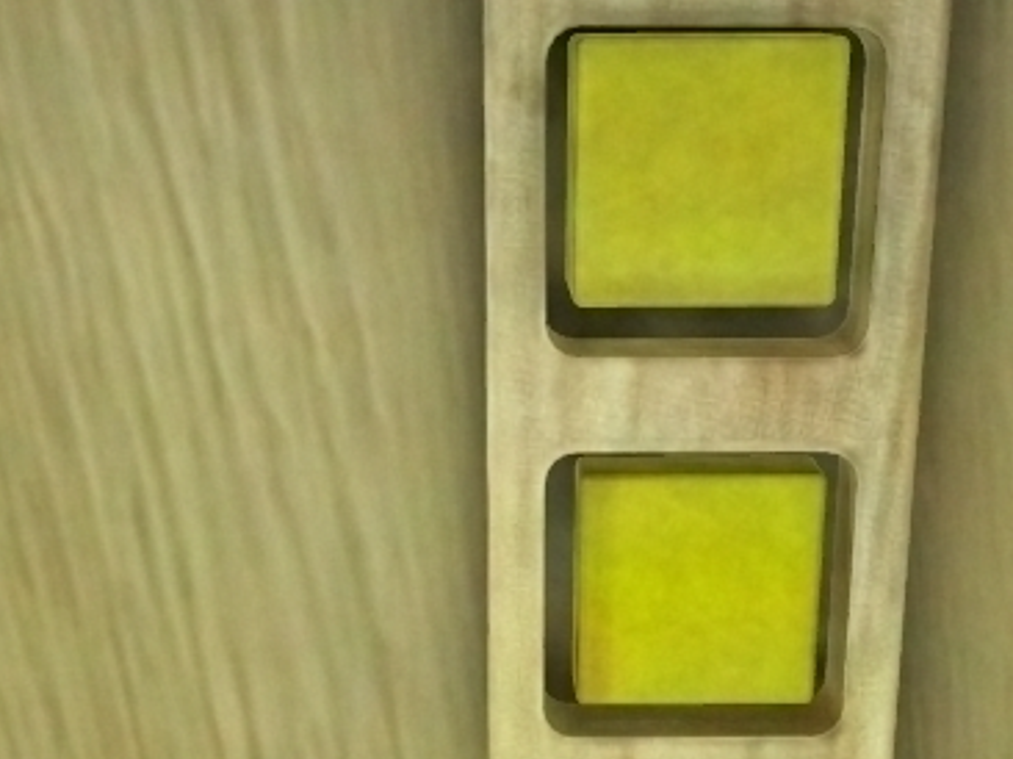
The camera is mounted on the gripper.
The yellow wooden block seen at 718,170 is at a depth of 8 inches.
